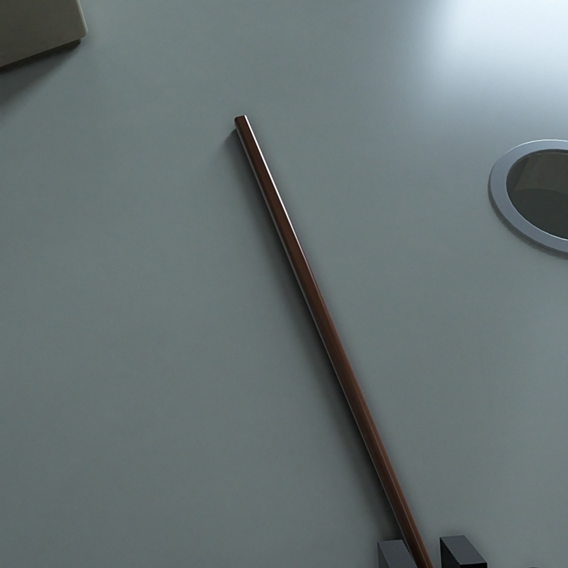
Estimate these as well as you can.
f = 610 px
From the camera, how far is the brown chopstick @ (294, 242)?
26.5 centimetres
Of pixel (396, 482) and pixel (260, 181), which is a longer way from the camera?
pixel (260, 181)
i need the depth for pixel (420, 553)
19.4 centimetres
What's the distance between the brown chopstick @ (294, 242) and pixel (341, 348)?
5.5 centimetres
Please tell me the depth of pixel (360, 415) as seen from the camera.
22.0 centimetres
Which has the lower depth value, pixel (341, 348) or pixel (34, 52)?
pixel (341, 348)
